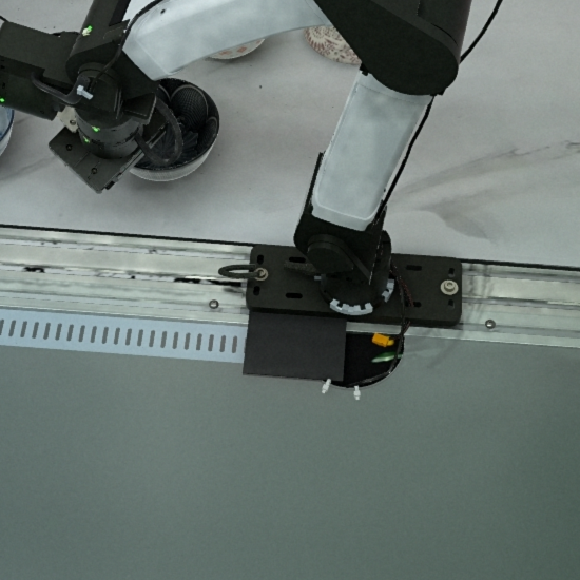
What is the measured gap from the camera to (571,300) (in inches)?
48.15

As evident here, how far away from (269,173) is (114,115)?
308 millimetres

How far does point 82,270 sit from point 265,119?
0.251 metres

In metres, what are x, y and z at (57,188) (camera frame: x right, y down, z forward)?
(-0.233, -0.102, 1.281)

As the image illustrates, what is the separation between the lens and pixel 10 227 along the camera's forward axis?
125.7cm

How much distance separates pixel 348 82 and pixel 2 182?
0.374 meters

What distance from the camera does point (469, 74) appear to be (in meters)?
1.363

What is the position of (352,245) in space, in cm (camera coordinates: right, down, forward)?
(5.3, -3.8, 110.1)

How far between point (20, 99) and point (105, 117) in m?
0.072

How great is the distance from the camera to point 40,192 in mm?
1278

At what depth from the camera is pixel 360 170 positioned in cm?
102.2

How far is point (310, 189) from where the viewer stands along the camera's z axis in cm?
109.1

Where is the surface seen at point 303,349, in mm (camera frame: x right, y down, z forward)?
(12, 54, 1187)

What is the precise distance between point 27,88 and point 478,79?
0.526 meters

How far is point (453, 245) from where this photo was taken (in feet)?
4.103

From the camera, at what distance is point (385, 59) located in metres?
0.878

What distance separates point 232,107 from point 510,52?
30.4cm

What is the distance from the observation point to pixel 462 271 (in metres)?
1.245
